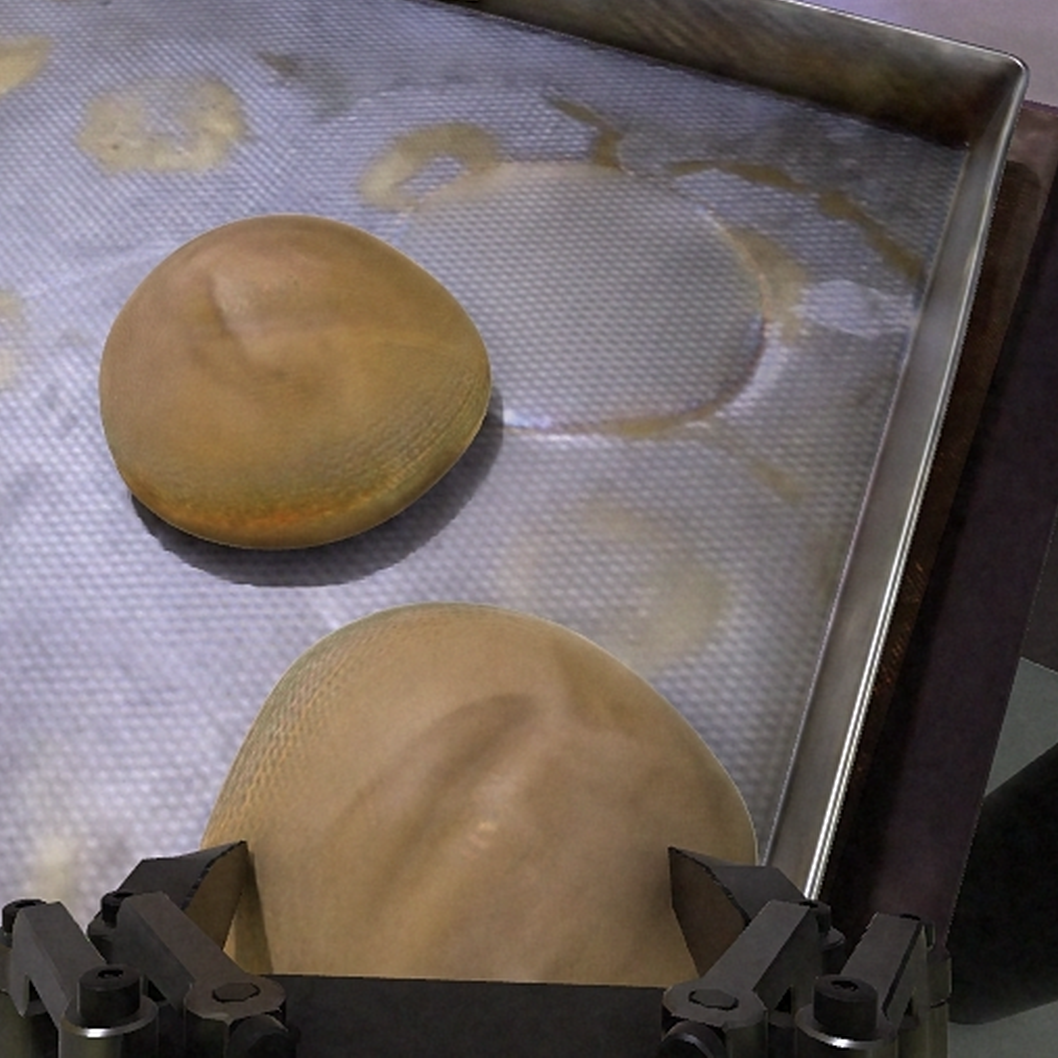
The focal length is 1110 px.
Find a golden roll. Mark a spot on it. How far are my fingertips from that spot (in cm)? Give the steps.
Where the fingertips would meet: pixel (453, 852), depth ≈ 23.0 cm
Golden roll: pixel (274, 374), depth ≈ 29.1 cm
Ahead = object depth − fingertip depth = 29.1 − 23.0 = 6.1 cm
Right of the fingertips ≈ -4.5 cm
Down from the fingertips ≈ -10.3 cm
Total distance = √(ahead² + right² + down²) = √(6.1² + (-4.5)² + (-10.3)²) = 12.8 cm
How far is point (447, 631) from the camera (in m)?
0.248
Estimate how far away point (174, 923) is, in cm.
14.1
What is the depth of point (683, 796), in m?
0.228
